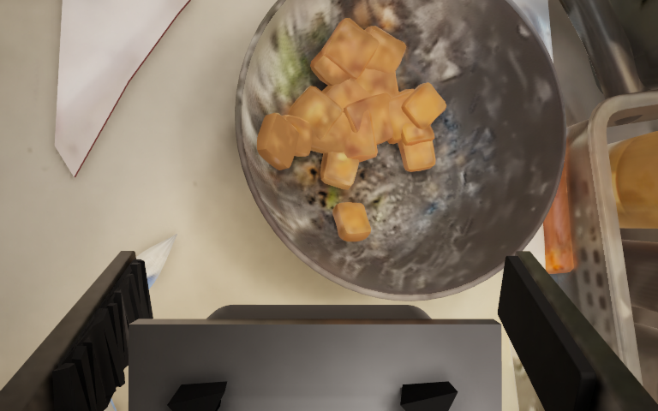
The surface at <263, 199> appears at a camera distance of 0.251 m.
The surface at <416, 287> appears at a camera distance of 0.271 m.
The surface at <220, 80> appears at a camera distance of 0.309 m.
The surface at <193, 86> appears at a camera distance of 0.305 m.
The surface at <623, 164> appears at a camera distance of 0.315 m.
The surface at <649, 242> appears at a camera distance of 0.363 m.
